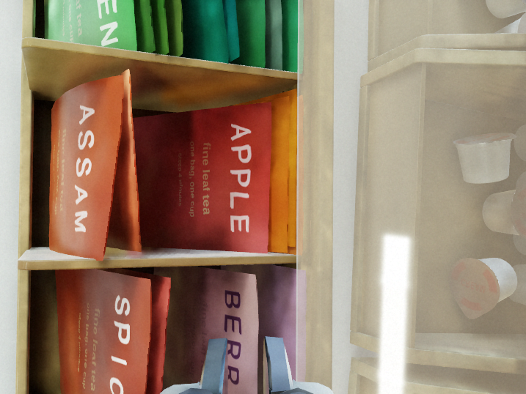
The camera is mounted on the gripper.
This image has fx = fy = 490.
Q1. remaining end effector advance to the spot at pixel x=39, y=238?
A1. ~5.6 cm

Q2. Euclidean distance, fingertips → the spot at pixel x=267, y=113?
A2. ~9.8 cm

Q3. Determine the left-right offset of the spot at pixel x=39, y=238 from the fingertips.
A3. Left: 9.6 cm

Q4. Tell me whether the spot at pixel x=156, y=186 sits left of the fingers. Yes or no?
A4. Yes

